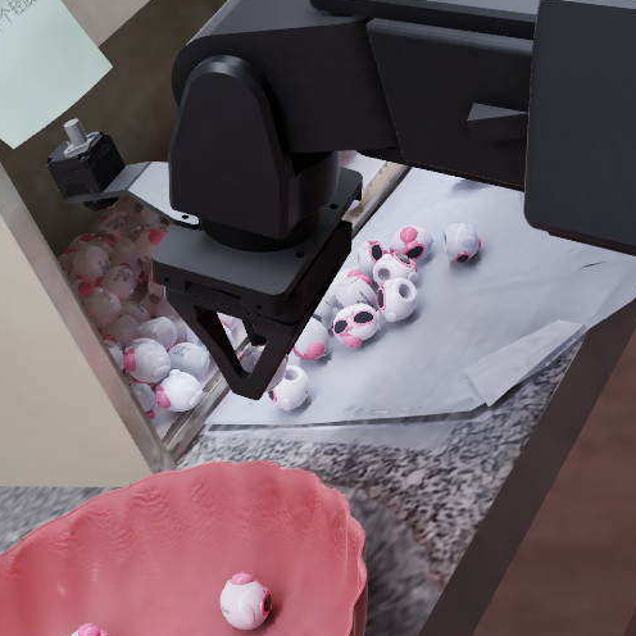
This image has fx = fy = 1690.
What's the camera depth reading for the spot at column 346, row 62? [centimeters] 67
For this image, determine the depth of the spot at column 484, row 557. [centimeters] 79
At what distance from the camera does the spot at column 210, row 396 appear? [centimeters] 97
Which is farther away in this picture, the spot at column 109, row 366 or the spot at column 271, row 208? spot at column 109, row 366
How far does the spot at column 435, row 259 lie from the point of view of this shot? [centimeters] 102
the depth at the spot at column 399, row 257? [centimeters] 100
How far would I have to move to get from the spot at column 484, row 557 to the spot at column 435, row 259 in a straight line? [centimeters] 28
